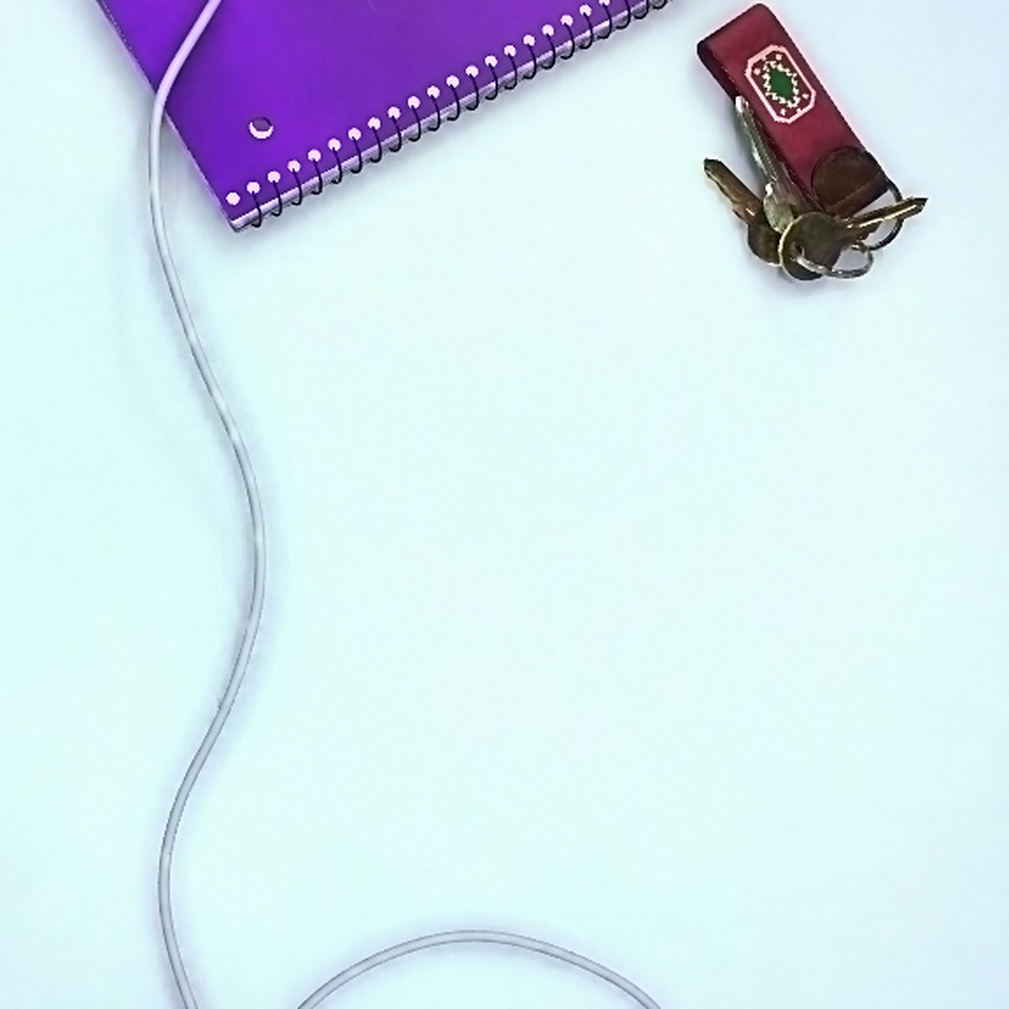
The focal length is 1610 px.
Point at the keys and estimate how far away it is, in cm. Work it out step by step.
Location: (799, 235)
Opposite edges: (697, 55), (872, 263)
Apparent size = sqrt((872 - 697)^2 + (263 - 55)^2) = 272 px
Physical size ≈ 9.7 cm
Depth = focal length * physical size / apparent size = 1610 * 9.7 / 272 = 57.4 cm
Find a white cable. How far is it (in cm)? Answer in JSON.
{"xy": [198, 28], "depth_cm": 54.4}
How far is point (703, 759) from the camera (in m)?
0.56
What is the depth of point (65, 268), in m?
0.55
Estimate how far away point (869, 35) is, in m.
0.59
